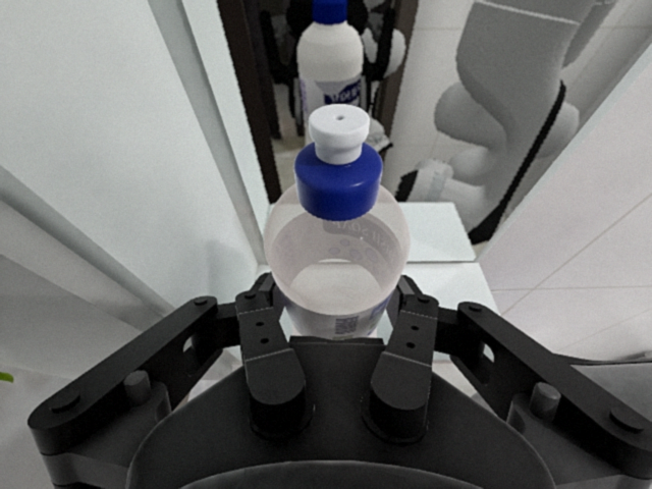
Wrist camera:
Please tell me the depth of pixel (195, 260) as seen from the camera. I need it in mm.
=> 169 millimetres
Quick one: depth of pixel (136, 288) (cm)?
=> 12.8 centimetres
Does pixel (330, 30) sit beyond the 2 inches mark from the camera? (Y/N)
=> Y
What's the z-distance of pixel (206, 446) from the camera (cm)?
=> 5.1 centimetres
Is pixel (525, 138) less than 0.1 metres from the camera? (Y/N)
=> N
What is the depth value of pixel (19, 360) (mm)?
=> 184 millimetres
